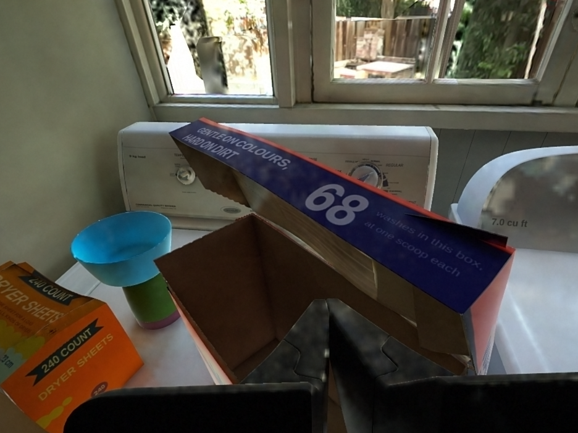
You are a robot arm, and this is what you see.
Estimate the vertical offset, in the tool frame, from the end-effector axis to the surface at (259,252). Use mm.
The gripper's vertical error to the surface at (259,252), expressed in its own frame, is 52 millimetres down.
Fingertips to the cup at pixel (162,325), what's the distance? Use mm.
About 425 millimetres straight-line.
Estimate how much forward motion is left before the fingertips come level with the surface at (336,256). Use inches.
4.1 inches from the fingertips.
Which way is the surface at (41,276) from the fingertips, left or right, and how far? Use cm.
Close to 33.3 centimetres to the left.
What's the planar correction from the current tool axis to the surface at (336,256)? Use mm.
The sideways and vertical offset from the gripper's axis to the surface at (336,256) is 18 millimetres to the right and 16 millimetres down.
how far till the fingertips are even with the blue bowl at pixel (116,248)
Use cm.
32.6 centimetres.
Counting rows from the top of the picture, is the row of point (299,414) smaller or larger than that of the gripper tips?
The row number is larger for point (299,414).
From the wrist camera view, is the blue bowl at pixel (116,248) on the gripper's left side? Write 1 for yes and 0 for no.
1
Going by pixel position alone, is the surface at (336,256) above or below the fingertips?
In the picture, the surface at (336,256) is above the fingertips.
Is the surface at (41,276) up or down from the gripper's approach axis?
To aim directly at the surface at (41,276), the end effector must shift, in its own frame, down.
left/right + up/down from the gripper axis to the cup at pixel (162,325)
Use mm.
In the gripper frame, pointing the fingers straight at the cup at pixel (162,325) calls for a shift of 215 millimetres to the left and 197 millimetres down.
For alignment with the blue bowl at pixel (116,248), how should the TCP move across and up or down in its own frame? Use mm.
You'd move 274 millimetres to the left and 82 millimetres down.
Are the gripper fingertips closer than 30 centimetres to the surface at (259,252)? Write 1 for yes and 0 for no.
1
